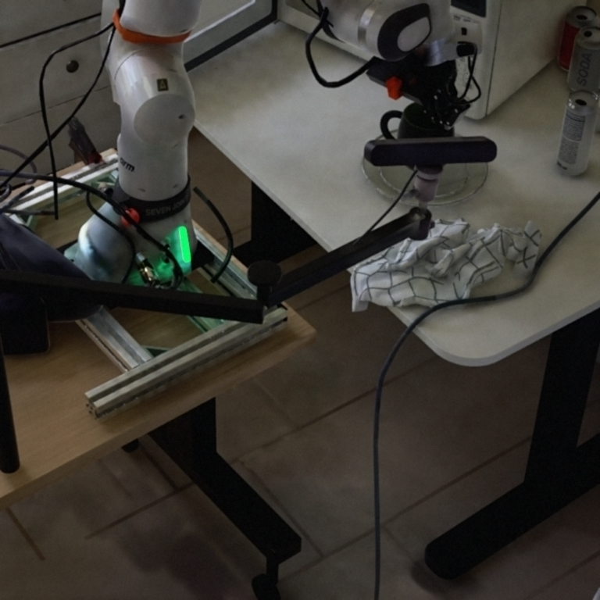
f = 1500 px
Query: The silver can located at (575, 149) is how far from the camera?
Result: 8.9 feet
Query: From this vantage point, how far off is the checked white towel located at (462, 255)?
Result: 8.3 feet
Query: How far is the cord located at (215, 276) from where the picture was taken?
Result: 7.9 feet
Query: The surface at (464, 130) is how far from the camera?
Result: 9.4 feet
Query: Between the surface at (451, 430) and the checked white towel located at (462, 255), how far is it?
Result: 2.8 feet
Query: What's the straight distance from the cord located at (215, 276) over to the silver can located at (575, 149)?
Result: 2.4 feet
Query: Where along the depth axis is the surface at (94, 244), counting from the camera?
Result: 8.0 feet
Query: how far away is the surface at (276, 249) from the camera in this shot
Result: 12.1 feet
